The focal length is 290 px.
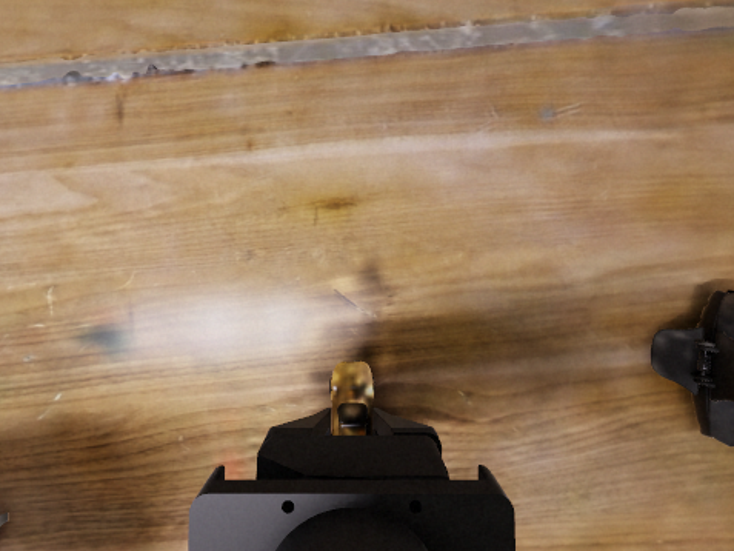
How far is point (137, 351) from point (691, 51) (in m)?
0.49

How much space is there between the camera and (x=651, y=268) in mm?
237

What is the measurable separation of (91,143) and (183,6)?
0.420 ft

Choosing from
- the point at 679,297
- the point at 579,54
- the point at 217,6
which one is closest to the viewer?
the point at 217,6

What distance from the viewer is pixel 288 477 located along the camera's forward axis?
0.372ft

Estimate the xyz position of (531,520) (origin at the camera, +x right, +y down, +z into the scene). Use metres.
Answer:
(0.117, 0.174, 0.244)

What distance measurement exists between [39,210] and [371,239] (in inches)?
9.84

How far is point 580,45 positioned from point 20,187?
0.45 meters

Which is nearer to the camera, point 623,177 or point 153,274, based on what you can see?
point 153,274

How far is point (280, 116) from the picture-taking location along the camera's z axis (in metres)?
0.20

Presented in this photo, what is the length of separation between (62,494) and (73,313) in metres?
0.13

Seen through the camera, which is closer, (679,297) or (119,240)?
(119,240)

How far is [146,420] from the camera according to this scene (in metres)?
0.21

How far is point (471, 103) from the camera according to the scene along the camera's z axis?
216 mm

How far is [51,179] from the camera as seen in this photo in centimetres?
19.5

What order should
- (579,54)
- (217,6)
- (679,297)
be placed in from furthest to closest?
(679,297), (579,54), (217,6)

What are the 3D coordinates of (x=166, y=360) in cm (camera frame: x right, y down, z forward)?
(-15.0, 5.9, 21.3)

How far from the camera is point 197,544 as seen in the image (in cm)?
9.8

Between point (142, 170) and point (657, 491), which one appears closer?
point (142, 170)

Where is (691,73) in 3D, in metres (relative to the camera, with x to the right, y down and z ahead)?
(0.257, -0.166, 0.229)

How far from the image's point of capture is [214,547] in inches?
3.87

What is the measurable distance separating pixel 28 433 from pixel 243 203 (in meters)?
0.23

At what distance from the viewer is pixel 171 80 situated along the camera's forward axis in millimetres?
196
